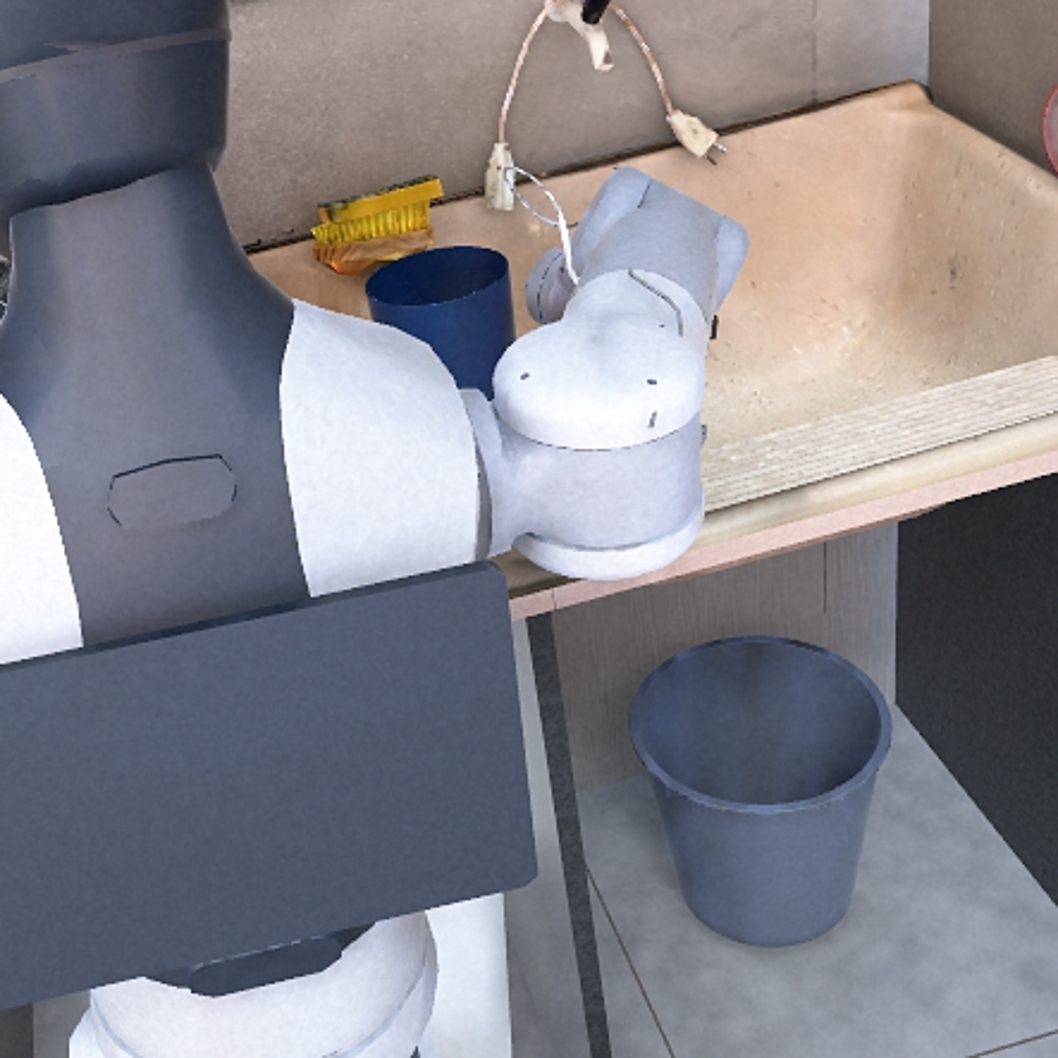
[request] Not the length, the width: how wide is the blue-grey bucket at column 739, row 822 in metres?
[reply] around 0.26 metres
